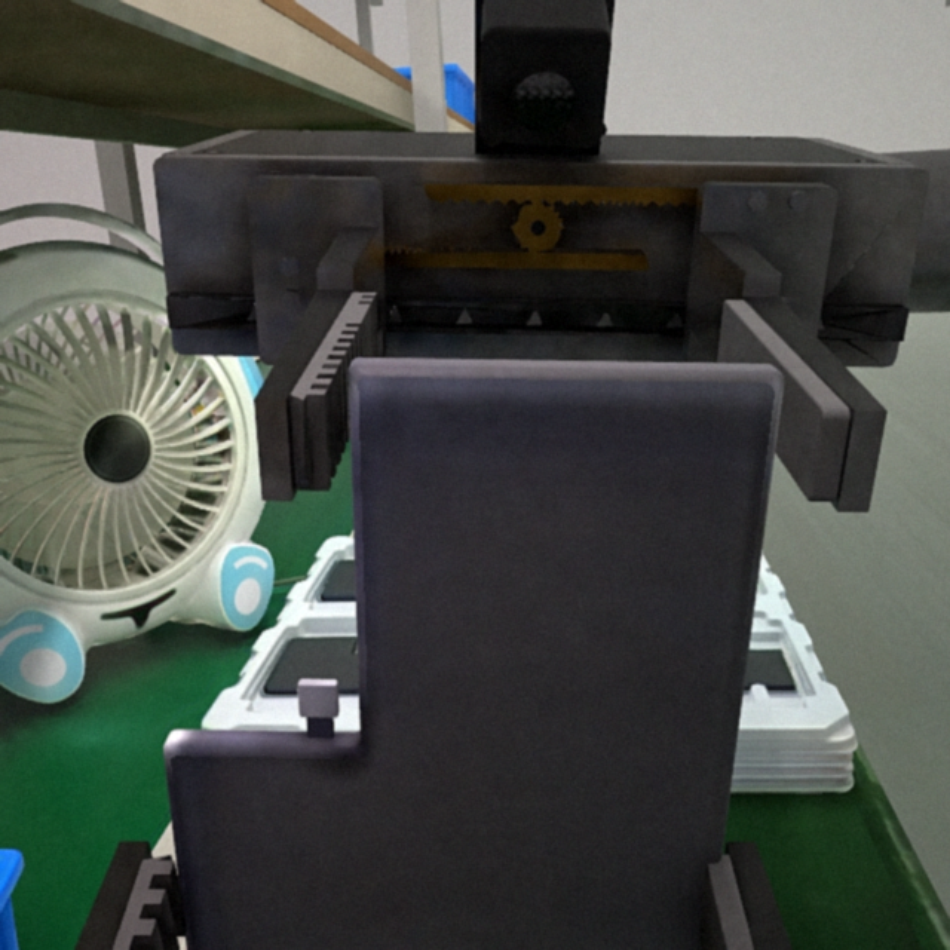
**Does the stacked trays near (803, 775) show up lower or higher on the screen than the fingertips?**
In the picture, the stacked trays near (803, 775) appears higher than the fingertips.

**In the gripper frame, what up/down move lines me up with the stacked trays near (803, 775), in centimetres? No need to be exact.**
Move the gripper 25 centimetres down.

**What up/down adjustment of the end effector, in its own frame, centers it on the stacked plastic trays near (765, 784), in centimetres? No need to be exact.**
The gripper should go 26 centimetres down.

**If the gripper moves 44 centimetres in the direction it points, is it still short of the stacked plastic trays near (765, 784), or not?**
Nope.

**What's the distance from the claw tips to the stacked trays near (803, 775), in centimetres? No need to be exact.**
39 centimetres from the fingertips.

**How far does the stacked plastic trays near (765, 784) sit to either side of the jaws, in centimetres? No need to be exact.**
About 14 centimetres right.

